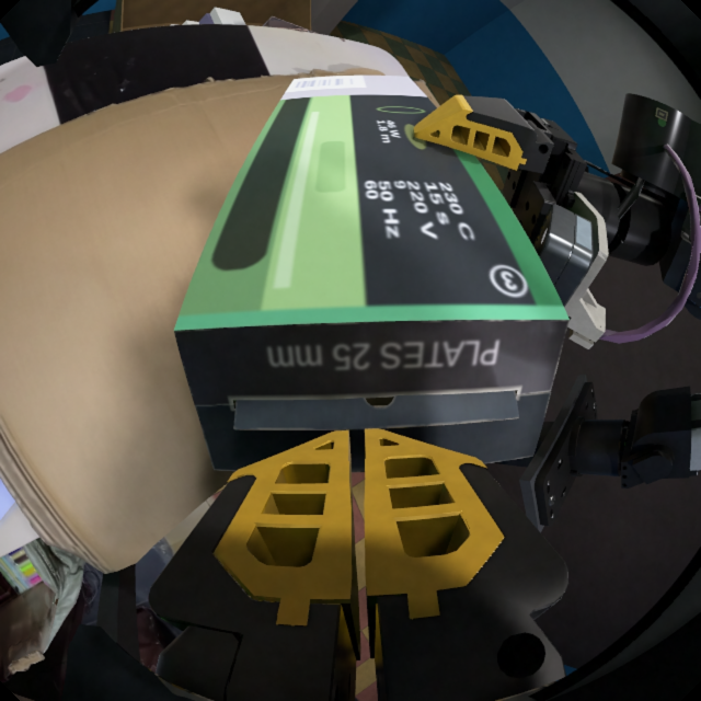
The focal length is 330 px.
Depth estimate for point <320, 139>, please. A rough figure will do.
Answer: Its depth is about 6 inches.
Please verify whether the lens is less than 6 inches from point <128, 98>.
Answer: No.
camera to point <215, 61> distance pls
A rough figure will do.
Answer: I'd estimate 13 inches.
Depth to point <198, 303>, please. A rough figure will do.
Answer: Point <198, 303> sits about 4 inches away.
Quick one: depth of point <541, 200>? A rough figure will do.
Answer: The depth is 6 inches.
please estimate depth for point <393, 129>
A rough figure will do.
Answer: It's roughly 7 inches from the lens.
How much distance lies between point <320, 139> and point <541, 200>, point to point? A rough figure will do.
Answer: roughly 5 inches
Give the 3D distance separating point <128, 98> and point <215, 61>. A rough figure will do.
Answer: roughly 6 inches
